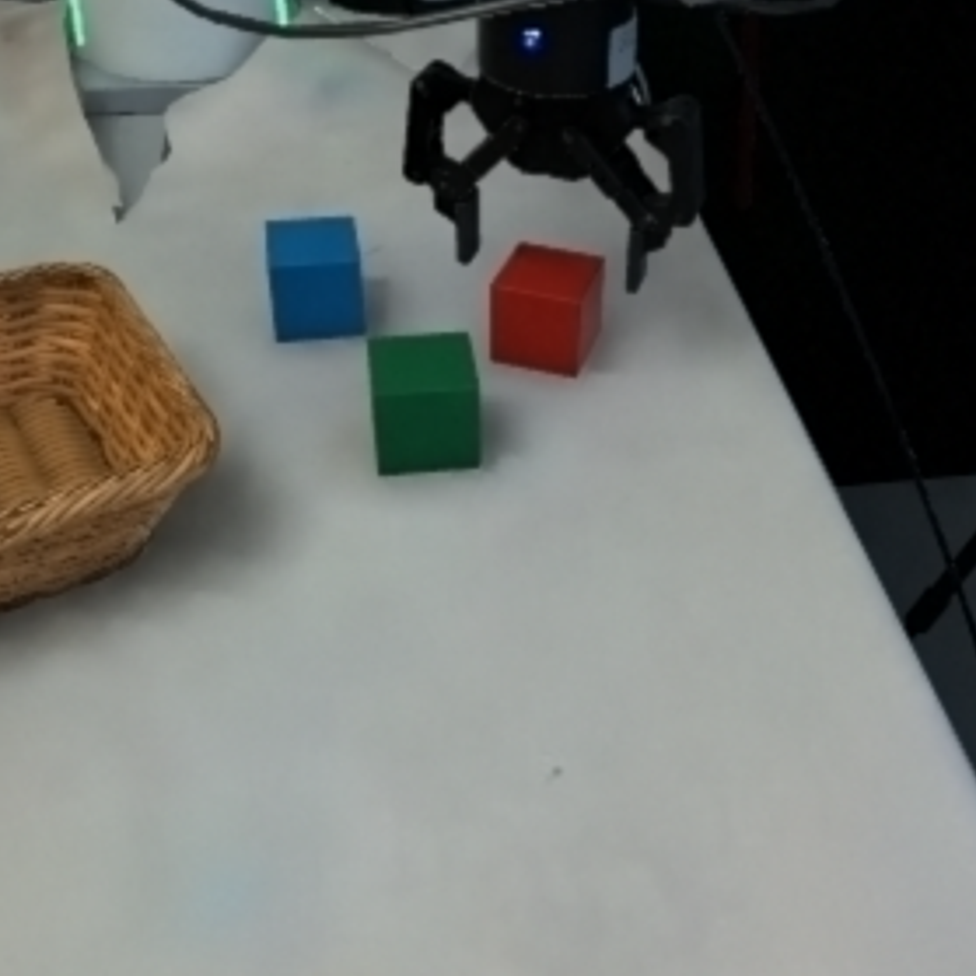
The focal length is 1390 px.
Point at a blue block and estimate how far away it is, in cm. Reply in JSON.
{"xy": [323, 309], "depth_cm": 74.8}
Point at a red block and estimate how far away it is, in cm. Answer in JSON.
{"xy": [550, 316], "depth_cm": 72.2}
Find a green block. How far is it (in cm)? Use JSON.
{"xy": [439, 414], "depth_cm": 65.2}
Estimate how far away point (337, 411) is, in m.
0.710
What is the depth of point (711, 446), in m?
0.701
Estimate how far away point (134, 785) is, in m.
0.517
